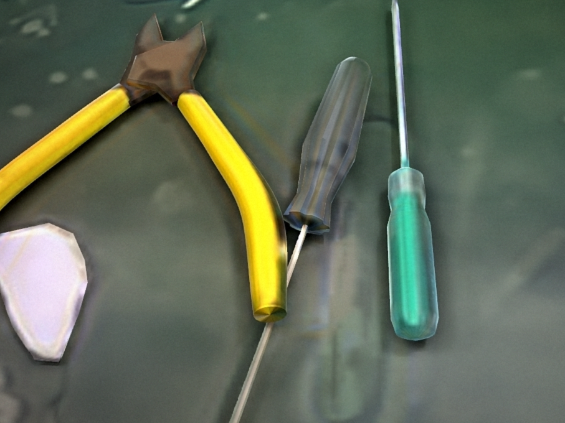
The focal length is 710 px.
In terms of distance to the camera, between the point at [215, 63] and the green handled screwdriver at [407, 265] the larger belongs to the point at [215, 63].
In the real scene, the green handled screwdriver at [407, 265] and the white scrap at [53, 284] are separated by 103 mm, point to point.
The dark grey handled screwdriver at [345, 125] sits 211 mm from the camera.
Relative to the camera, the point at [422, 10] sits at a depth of 254 mm.
